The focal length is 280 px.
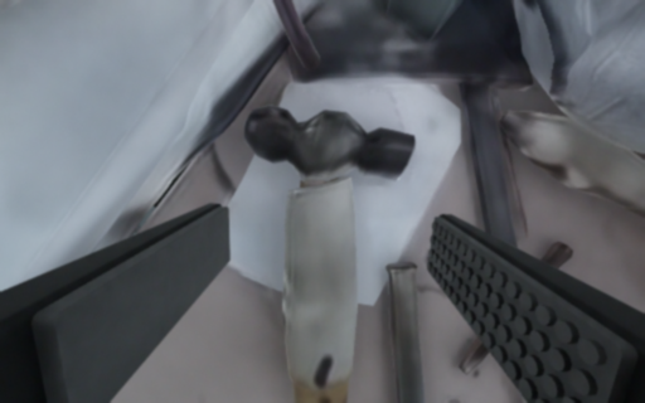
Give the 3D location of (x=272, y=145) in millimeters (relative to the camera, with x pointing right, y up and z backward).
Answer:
(-23, 26, -130)

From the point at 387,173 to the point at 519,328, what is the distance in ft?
0.346

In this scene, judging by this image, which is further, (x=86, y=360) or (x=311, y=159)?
(x=311, y=159)

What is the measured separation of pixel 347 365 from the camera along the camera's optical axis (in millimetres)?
138

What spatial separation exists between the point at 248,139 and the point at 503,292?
118 mm

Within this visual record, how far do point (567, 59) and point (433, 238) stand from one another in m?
0.099

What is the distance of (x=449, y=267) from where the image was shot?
0.268 ft

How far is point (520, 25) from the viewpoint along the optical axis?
146 mm

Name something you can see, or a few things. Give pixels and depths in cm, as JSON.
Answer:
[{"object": "curved dark brown rod", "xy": [290, 15], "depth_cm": 11.7}, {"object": "ball peen hammer", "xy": [329, 150], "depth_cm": 13.2}]

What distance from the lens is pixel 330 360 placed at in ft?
0.441

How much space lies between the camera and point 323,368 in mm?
134

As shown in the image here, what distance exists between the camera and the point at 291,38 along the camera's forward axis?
0.406 feet

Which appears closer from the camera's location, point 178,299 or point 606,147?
point 178,299

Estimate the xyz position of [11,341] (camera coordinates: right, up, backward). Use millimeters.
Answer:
(-37, -17, -33)

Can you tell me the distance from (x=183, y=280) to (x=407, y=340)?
13.1cm

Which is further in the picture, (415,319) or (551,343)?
(415,319)

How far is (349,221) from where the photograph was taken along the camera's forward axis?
13.8 centimetres

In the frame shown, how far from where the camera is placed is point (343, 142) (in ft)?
0.442
